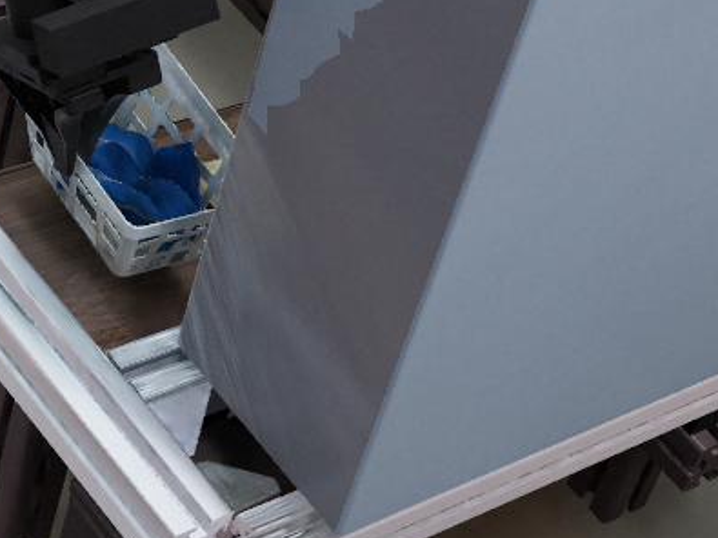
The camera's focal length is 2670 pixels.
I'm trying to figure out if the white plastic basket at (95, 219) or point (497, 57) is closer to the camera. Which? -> Point (497, 57) is closer to the camera.
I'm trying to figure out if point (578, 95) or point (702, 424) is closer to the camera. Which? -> Point (578, 95) is closer to the camera.
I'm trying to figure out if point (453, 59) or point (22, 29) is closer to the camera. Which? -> Point (453, 59) is closer to the camera.
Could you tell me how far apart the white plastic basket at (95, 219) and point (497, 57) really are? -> About 1.4 ft apart.
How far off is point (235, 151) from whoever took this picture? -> About 4.5 ft.
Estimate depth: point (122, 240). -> I'd say 4.8 ft.
